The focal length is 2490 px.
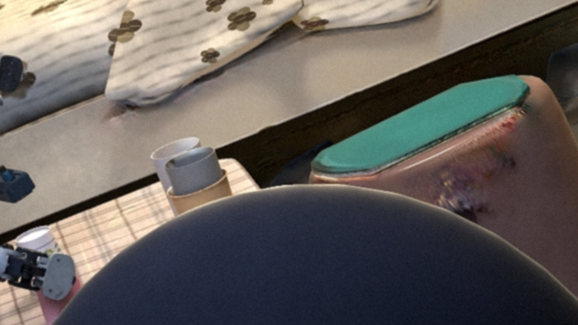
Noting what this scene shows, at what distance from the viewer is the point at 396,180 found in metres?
3.62

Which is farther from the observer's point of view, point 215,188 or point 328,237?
point 215,188

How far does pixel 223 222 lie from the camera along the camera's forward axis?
2.56 meters

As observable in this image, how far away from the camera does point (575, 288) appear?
3.74 m

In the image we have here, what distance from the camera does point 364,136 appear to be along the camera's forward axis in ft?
12.42

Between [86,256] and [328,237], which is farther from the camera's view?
[86,256]

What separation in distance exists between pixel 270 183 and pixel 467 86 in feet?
4.47

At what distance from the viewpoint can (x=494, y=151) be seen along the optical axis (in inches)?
143.99

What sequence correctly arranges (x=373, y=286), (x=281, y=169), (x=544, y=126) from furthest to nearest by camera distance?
(x=281, y=169) > (x=544, y=126) > (x=373, y=286)

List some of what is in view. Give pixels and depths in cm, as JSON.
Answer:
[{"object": "cup", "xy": [190, 163], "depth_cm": 342.7}]

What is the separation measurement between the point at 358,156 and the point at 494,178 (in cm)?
20.5

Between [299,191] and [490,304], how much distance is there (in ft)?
0.76

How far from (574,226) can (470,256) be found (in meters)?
1.19

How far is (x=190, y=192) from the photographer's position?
11.046ft

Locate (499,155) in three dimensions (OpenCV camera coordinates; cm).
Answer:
(30.9, -1.1, 366.2)

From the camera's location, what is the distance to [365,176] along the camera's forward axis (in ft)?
11.92

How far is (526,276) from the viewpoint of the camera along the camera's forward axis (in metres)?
2.62

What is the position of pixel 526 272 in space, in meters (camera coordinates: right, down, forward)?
(0.249, 0.116, 2.623)
